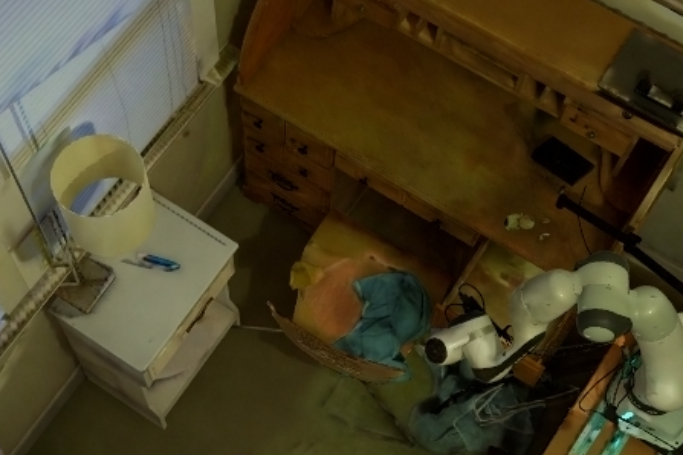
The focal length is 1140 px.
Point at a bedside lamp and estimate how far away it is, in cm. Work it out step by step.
Position in the image: (89, 231)
Edges: (82, 137), (128, 251)
Apparent size = √((128 - 82)² + (251 - 137)²) = 123 px
Real size ≈ 31.0 cm
Depth = focal length × real size / apparent size = 1140 × 31.0 / 123 = 287.3 cm
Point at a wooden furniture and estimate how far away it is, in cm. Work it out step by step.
Position in the image: (318, 148)
Edges: (240, 106), (331, 159)
Apparent size = √((331 - 240)² + (159 - 106)²) = 105 px
Real size ≈ 34.0 cm
Depth = focal length × real size / apparent size = 1140 × 34.0 / 105 = 369.1 cm
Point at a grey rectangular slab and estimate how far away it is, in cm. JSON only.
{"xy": [645, 57], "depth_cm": 305.7}
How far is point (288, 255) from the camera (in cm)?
412.5
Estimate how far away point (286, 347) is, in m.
3.985
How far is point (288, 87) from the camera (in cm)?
351.1
